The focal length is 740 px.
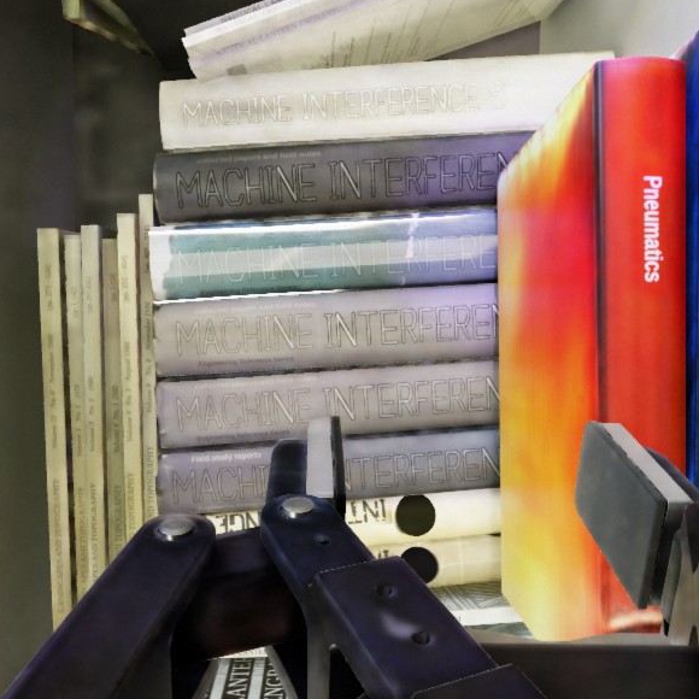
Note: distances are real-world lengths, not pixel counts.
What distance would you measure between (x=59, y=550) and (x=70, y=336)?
126 mm

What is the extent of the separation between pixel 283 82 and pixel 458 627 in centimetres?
37.6

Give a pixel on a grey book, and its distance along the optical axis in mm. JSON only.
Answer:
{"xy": [303, 345], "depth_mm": 418}

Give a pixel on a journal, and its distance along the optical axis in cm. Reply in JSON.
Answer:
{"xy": [131, 270], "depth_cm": 41.4}

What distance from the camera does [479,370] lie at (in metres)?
0.424

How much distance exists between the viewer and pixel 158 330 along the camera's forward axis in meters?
0.417

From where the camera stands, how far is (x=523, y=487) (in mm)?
355

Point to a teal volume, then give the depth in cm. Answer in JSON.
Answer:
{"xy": [334, 242], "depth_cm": 41.2}

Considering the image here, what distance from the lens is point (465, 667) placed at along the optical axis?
7.8cm

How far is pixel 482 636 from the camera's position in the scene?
0.093 m

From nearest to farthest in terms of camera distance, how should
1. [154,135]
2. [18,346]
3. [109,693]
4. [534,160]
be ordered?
[109,693]
[534,160]
[18,346]
[154,135]

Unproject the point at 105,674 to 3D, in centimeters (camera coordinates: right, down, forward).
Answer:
(-2.7, 3.6, 8.2)

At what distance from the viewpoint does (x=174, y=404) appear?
0.425 m

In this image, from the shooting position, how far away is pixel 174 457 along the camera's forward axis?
0.429 m

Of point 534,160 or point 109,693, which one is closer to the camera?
point 109,693

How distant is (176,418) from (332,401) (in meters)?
0.090

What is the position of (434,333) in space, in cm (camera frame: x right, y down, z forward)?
(4.8, -0.9, 41.7)

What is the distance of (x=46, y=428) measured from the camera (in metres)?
0.427

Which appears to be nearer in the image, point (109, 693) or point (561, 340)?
point (109, 693)

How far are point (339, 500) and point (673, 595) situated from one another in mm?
57
